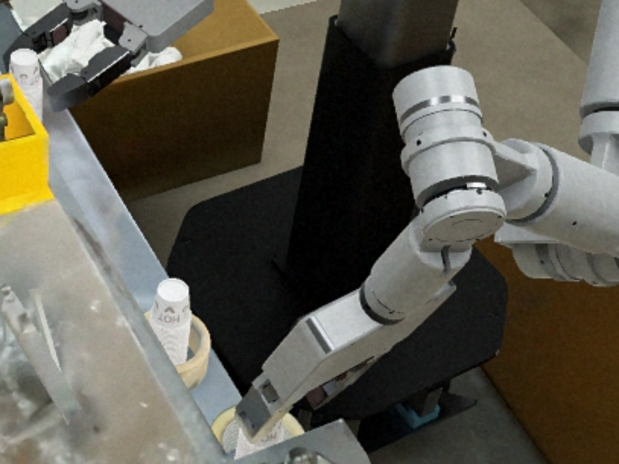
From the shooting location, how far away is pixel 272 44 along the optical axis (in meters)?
2.743

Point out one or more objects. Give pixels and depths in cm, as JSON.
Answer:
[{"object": "yellow guard box", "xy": [11, 180], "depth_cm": 156.9}]

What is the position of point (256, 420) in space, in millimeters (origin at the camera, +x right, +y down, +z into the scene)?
(-52, 181, 1368)

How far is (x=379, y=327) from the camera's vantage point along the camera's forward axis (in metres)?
1.215

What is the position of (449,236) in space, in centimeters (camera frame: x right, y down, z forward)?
(10.8, 0.3, 109.8)

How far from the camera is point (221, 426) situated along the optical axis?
1.563 metres

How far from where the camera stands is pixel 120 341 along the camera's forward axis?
1466 millimetres

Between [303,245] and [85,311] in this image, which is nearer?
[85,311]

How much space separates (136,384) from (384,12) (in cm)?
72.7

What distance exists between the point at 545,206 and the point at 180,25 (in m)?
0.910

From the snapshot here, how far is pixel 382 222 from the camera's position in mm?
2228

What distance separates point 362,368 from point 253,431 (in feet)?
0.406

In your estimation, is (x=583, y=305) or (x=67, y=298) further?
(x=583, y=305)

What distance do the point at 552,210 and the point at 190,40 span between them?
2.017 metres

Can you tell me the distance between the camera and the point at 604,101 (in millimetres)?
1381

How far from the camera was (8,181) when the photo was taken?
156.8 cm

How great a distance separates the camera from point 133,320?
1488 millimetres

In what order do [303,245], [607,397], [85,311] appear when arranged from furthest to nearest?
[607,397], [303,245], [85,311]
